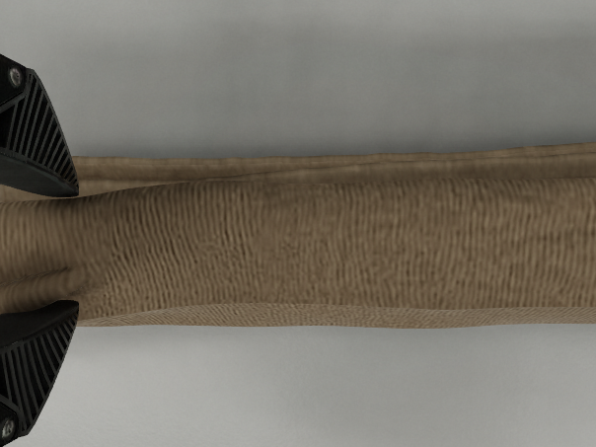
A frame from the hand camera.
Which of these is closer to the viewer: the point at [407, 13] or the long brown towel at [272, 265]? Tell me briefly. It's the long brown towel at [272, 265].
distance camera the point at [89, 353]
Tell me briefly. The camera is 294 millimeters from the point at [89, 353].
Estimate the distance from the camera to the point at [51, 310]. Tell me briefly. I'd estimate 181 millimeters.
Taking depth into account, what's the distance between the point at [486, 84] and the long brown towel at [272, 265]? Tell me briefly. Around 122 millimeters, point to point.
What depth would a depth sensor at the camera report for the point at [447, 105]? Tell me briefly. 241 millimeters, roughly.
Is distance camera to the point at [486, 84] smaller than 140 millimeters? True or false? false
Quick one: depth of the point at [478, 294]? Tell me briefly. The depth is 192 millimeters.
